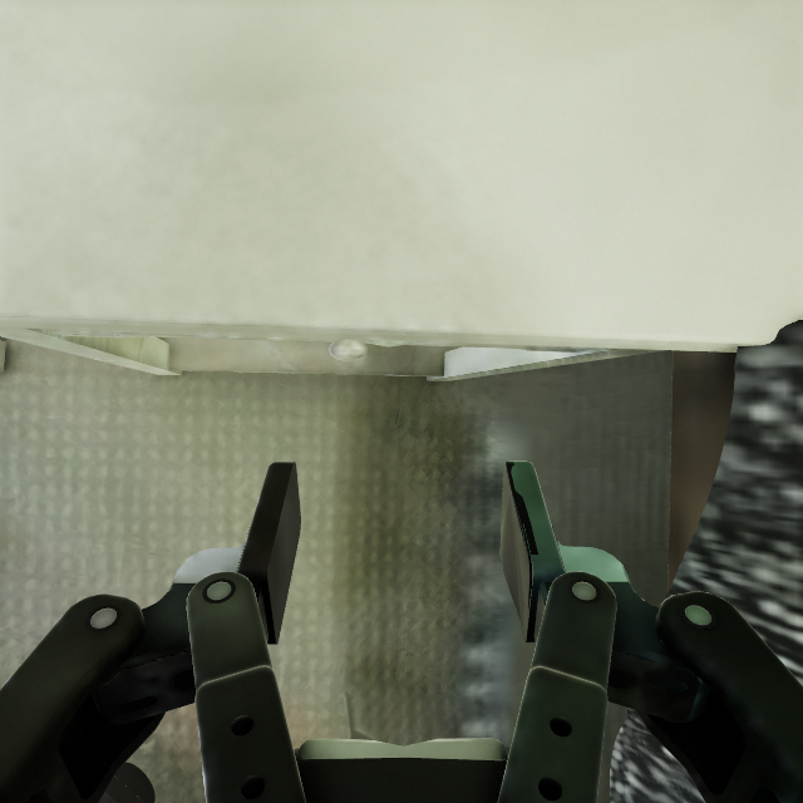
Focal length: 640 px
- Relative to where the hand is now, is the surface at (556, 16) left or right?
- Right
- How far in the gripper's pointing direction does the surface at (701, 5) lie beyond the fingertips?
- 0.026m
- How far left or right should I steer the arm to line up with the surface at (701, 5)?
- Right by 0.062m
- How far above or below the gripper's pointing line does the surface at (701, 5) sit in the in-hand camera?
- Up by 0.104m
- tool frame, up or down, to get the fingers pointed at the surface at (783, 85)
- Up
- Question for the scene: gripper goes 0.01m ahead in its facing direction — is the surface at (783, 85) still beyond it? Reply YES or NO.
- YES
